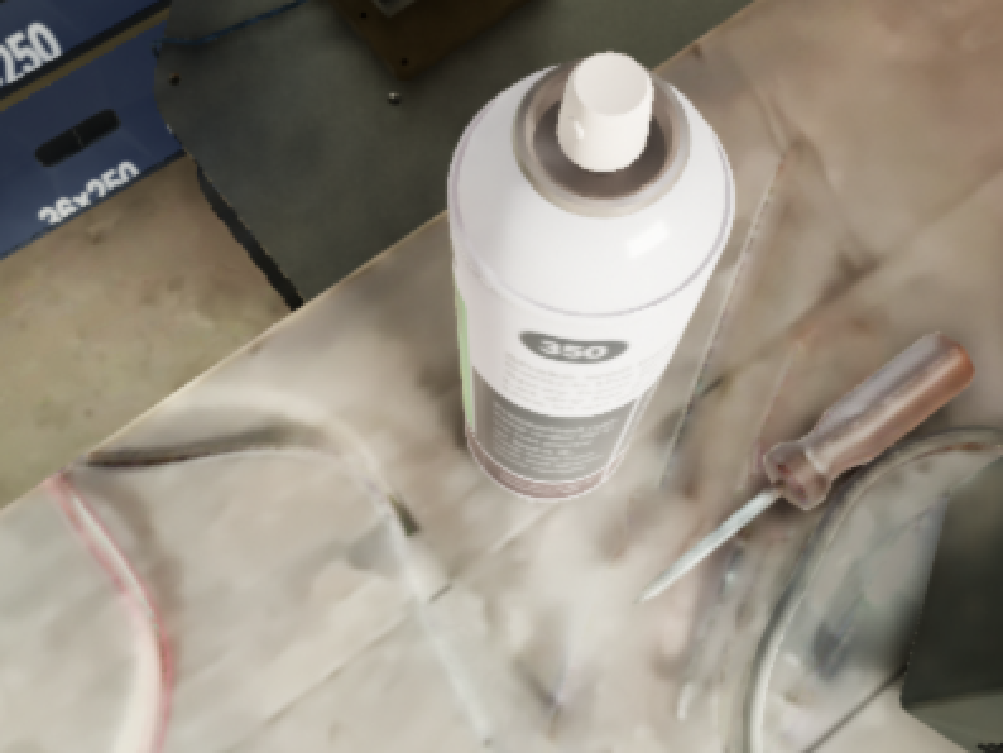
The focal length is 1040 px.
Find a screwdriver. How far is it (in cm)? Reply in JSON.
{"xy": [885, 403], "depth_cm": 32.8}
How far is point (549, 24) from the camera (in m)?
0.93
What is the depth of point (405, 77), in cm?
90.5
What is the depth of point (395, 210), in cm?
87.5
